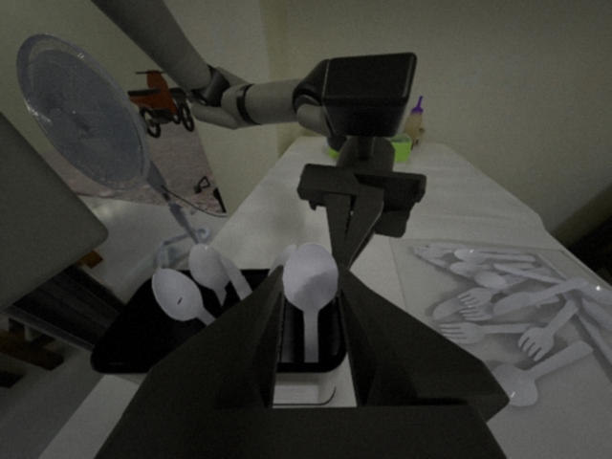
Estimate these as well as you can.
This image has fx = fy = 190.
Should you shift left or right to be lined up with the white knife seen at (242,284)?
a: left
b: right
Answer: a: left
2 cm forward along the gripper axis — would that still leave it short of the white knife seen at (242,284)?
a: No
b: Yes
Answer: b: Yes
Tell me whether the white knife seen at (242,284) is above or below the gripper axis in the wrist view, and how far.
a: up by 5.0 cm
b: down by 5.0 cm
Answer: b: down by 5.0 cm
